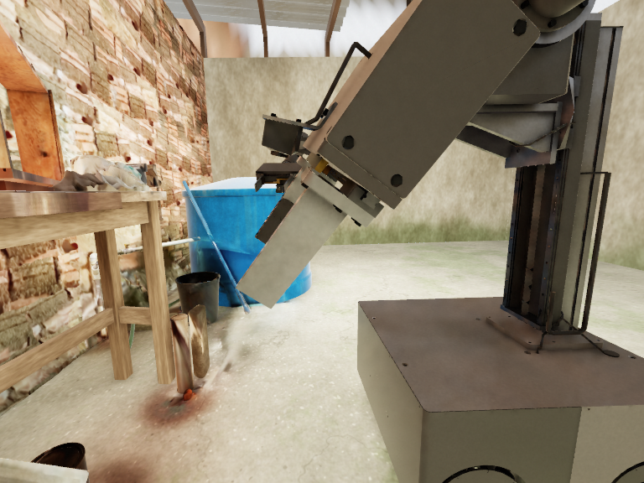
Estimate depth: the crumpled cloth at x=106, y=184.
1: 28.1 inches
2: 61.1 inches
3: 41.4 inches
1: 28.1 inches
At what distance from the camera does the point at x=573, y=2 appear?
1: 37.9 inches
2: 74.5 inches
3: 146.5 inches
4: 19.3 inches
4: 19.3 inches
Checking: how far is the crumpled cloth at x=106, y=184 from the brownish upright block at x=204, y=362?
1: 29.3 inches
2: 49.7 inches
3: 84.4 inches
1: 29.3 inches
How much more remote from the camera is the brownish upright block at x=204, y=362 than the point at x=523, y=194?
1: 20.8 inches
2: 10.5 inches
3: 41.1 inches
2: 10.5 inches
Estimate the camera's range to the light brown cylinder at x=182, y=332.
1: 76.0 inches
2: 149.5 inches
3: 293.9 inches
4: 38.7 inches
4: 38.7 inches
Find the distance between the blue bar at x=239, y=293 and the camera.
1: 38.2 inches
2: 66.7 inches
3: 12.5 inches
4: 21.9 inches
2: 66.7 inches
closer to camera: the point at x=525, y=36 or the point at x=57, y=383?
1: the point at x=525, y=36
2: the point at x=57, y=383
1: the point at x=525, y=36
